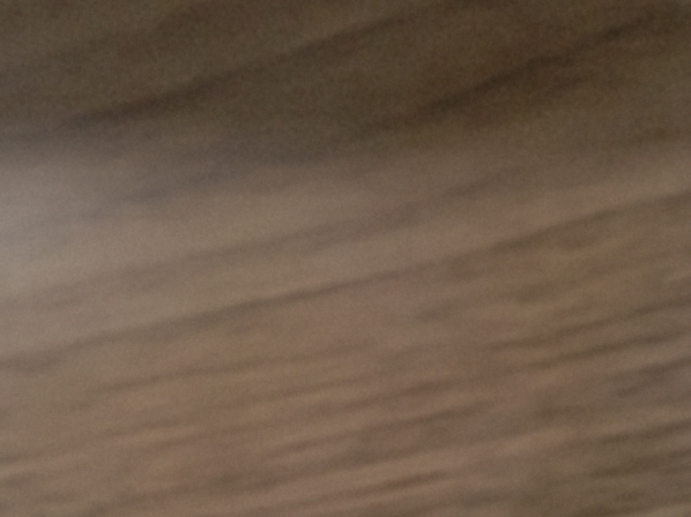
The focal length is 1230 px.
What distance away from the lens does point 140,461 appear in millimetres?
134

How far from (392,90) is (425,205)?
0.013m

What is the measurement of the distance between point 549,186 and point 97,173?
0.049 m

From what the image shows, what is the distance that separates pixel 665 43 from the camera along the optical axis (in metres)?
0.134

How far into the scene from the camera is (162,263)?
0.421 feet

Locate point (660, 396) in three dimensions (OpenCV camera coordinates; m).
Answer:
(0.035, 0.016, 0.146)

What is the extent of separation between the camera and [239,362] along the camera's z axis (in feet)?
0.438

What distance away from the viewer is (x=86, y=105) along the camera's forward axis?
122 millimetres

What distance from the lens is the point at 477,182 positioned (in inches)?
5.27

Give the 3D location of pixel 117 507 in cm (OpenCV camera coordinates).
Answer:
(-2.5, 2.7, 13.5)

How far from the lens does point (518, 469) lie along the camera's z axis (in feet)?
0.475

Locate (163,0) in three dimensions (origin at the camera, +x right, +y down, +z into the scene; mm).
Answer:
(-18, -26, 121)

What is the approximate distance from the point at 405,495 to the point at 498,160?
0.130ft

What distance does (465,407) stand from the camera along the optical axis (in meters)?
0.141

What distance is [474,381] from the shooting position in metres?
0.140
